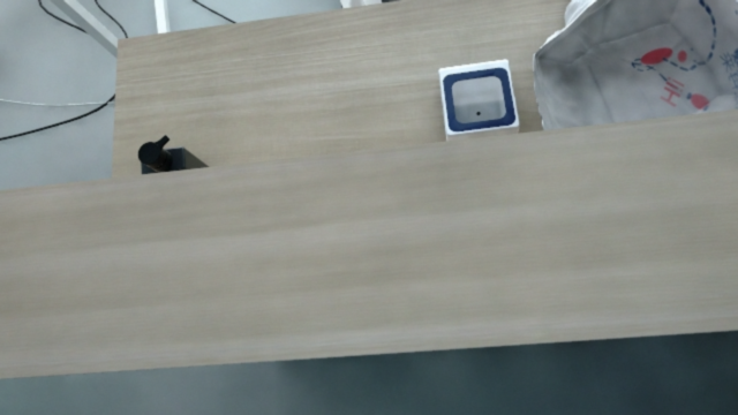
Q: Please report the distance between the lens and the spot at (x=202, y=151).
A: 915 mm
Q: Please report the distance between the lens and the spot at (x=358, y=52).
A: 916 mm
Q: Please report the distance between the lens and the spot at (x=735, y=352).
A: 1416 mm
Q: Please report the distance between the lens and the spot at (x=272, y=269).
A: 580 mm
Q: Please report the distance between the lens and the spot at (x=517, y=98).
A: 863 mm
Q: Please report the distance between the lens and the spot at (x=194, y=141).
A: 921 mm
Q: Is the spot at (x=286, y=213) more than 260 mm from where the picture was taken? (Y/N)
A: Y
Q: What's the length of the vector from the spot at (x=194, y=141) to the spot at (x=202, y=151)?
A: 22 mm
